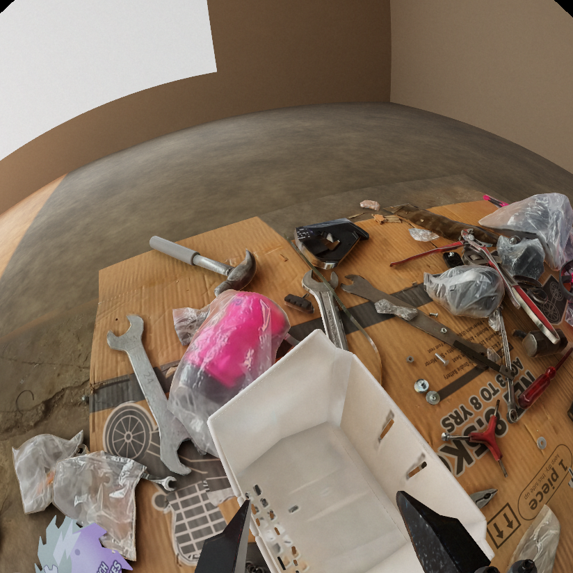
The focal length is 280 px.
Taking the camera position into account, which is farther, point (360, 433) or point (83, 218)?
point (83, 218)

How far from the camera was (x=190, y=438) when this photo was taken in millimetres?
273

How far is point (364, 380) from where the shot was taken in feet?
0.747

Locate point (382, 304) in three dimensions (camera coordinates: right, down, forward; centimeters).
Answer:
(14.3, 2.5, 40.1)

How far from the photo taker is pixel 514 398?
27.0 cm

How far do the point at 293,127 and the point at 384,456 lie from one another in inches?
63.37

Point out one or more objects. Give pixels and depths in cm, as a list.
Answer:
- white plastic basket [352,519]: 18.9 cm
- flat silver spanner [142,373]: 33.4 cm
- dark flat wrench [361,285]: 43.9 cm

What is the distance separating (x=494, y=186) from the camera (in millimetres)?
804

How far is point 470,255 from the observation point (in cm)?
45.8

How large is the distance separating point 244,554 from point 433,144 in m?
1.572

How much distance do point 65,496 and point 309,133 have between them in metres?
1.544

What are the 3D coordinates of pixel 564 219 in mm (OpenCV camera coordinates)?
(581, -154, 370)

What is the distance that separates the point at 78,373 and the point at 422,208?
0.799m

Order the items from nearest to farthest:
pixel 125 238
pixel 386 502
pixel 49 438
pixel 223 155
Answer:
pixel 386 502 < pixel 49 438 < pixel 125 238 < pixel 223 155

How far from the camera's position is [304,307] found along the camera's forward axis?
40.2 cm

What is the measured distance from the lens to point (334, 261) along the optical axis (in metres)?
0.468

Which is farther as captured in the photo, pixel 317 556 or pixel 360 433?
pixel 360 433

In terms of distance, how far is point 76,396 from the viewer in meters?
0.333
